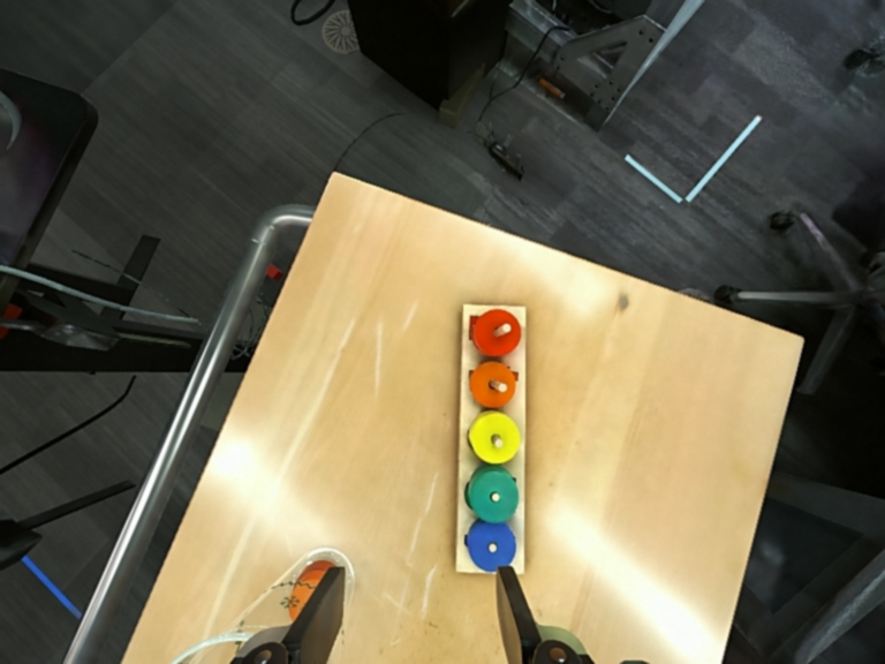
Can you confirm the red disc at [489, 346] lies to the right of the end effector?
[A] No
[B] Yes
B
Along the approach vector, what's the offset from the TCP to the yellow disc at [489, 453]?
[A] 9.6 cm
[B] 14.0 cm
A
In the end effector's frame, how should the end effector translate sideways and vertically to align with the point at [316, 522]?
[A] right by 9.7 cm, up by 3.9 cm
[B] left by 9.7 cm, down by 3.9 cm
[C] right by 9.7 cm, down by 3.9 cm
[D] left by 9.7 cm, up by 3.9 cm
B
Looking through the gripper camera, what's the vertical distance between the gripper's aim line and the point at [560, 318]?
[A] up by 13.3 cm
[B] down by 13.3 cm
A
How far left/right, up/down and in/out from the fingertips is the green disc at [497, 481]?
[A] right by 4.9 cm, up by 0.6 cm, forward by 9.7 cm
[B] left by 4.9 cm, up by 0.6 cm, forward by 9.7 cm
A
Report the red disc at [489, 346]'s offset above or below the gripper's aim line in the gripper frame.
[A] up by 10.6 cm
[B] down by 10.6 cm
A
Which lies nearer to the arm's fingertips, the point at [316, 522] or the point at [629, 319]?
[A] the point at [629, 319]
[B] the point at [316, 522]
B
